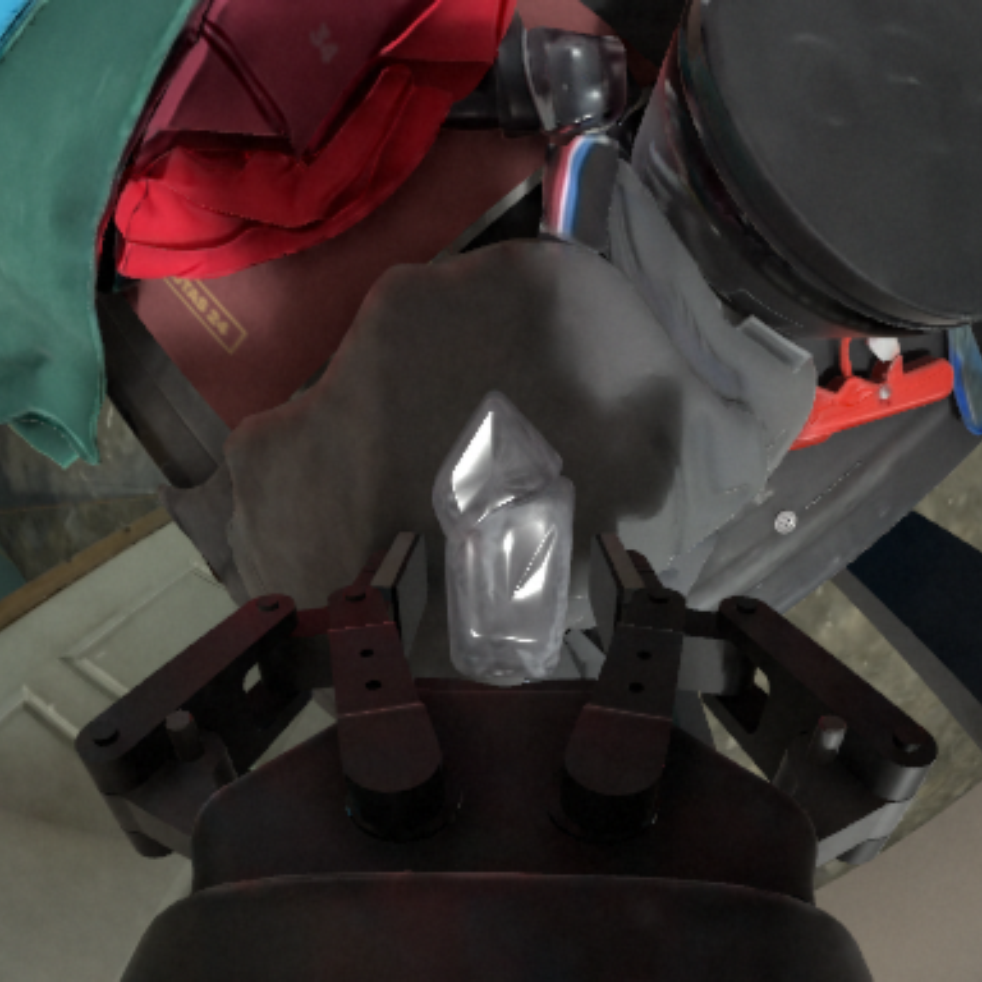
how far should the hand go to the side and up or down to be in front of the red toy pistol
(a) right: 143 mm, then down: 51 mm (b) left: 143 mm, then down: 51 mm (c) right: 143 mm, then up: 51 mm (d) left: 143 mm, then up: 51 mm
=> (c) right: 143 mm, then up: 51 mm
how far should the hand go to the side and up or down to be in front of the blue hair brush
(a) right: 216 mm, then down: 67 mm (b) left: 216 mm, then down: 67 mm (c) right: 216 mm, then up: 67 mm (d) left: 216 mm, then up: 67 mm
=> (c) right: 216 mm, then up: 67 mm
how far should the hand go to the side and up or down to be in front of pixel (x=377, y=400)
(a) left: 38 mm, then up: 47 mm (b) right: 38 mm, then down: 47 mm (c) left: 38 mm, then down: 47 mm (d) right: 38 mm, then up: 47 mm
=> (a) left: 38 mm, then up: 47 mm
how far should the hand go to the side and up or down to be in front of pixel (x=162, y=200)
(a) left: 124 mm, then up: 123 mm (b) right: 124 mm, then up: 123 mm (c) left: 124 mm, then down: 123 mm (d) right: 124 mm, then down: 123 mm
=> (a) left: 124 mm, then up: 123 mm
